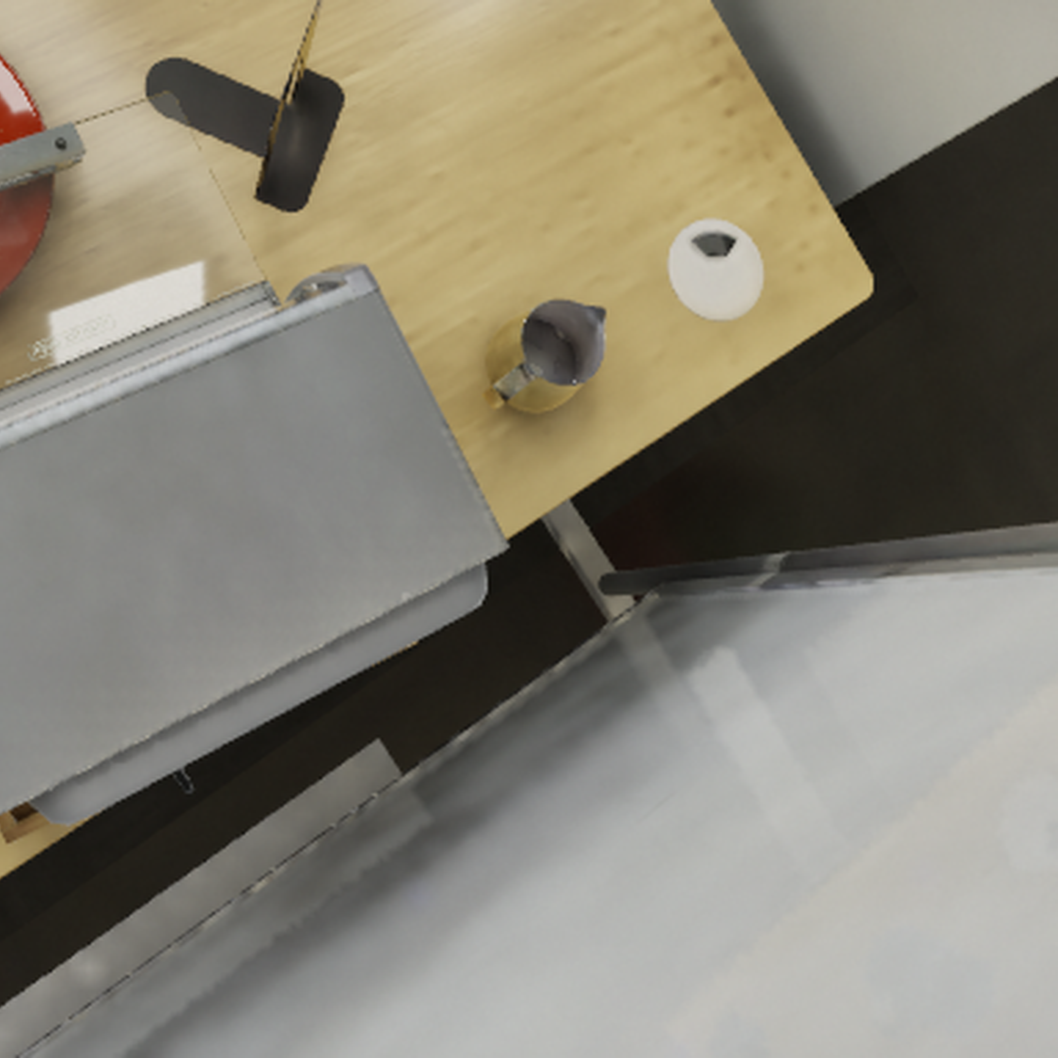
need width of the metal milk pitcher
In cm, please. Format: JSON Answer: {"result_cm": 9.3}
What's the camera depth reading for the metal milk pitcher, in cm? Format: JSON Answer: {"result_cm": 108.9}
Where along the depth axis is the black bookend, counting from the camera, in cm? Format: JSON Answer: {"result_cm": 102.6}
